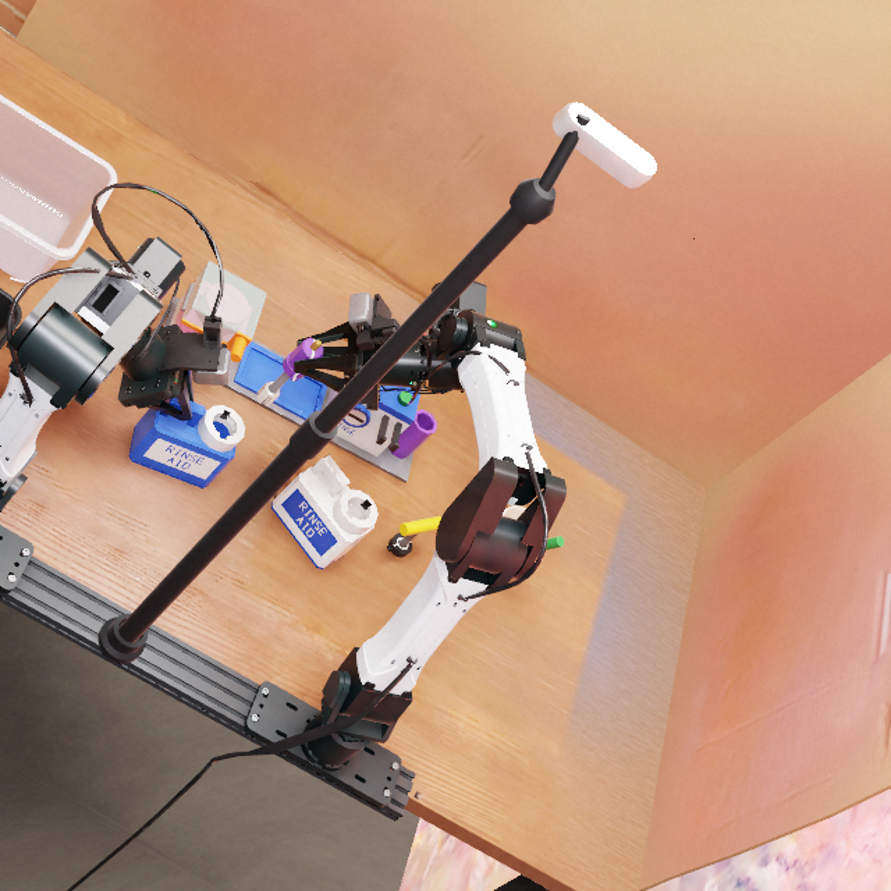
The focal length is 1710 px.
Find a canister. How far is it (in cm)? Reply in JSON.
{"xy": [206, 436], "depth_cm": 207.1}
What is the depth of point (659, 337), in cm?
248.0
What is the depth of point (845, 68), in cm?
210.0
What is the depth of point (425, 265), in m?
2.484
